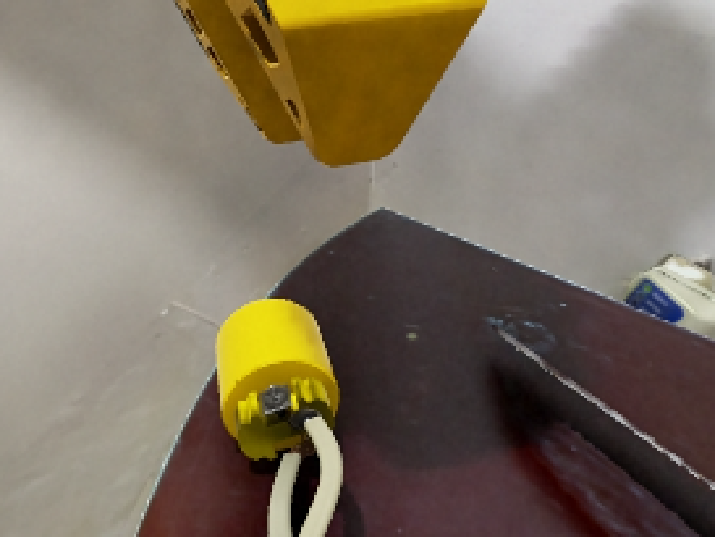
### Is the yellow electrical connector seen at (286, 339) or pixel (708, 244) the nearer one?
The yellow electrical connector seen at (286, 339)

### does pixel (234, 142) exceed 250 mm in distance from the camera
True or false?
True

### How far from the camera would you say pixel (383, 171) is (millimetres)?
~665 mm

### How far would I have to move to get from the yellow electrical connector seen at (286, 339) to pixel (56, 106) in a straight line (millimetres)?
~374 mm

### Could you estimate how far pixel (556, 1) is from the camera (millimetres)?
~452 mm

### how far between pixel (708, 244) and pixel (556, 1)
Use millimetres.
~200 mm

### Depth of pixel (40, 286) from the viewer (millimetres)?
~504 mm

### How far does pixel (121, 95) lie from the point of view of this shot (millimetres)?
~468 mm

